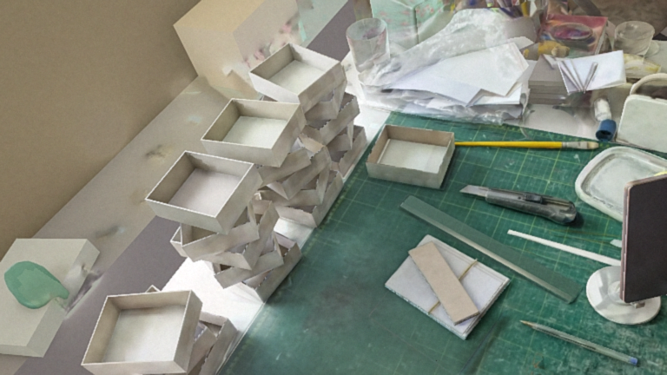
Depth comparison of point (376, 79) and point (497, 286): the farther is point (376, 79).
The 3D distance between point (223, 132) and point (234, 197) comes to 18.3 cm.
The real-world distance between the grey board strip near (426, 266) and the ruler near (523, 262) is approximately 14.2 cm.
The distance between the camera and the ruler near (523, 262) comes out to 75.4 cm.
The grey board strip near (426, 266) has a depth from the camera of 77.5 cm.
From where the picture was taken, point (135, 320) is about 74.4 cm away.
